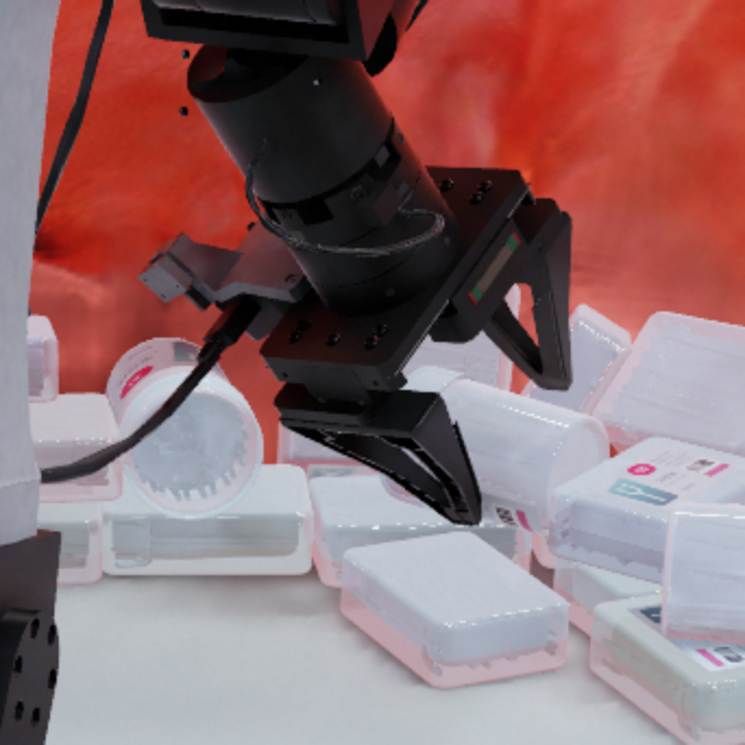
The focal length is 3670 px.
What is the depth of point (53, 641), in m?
1.032
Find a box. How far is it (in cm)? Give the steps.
Pixel: (465, 615)
Edges: (355, 625), (557, 593)
Apparent span = √((557 − 355)² + (625 − 593)²) = 205 px
Actual span ≈ 7.8 cm
Distance from the camera = focal length × actual span / apparent span = 3670 × 7.8 / 205 = 139.6 cm
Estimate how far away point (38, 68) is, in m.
1.014
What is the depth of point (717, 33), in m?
1.433
